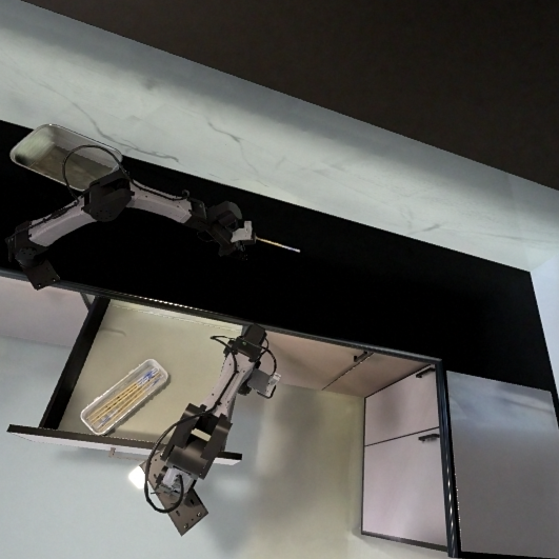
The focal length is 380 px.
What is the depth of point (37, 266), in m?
1.15
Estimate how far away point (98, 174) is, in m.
1.38
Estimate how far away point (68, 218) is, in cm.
101.8
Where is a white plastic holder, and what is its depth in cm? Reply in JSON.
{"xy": [131, 377], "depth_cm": 126.7}
